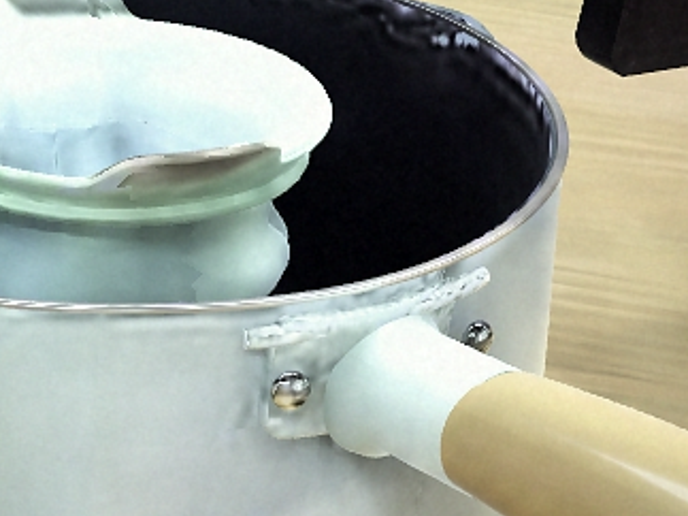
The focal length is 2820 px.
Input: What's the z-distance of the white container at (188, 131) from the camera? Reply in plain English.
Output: The scene depth at the white container at (188, 131) is 514 millimeters.
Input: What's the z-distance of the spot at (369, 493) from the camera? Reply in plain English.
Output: The scene depth at the spot at (369, 493) is 448 millimeters.
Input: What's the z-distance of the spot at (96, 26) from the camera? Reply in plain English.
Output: The scene depth at the spot at (96, 26) is 519 millimeters.
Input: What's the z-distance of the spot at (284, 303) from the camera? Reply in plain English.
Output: The scene depth at the spot at (284, 303) is 424 millimeters.
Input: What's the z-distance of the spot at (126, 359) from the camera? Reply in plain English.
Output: The scene depth at the spot at (126, 359) is 422 millimeters.
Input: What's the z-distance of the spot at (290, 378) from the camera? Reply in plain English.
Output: The scene depth at the spot at (290, 378) is 424 millimeters.
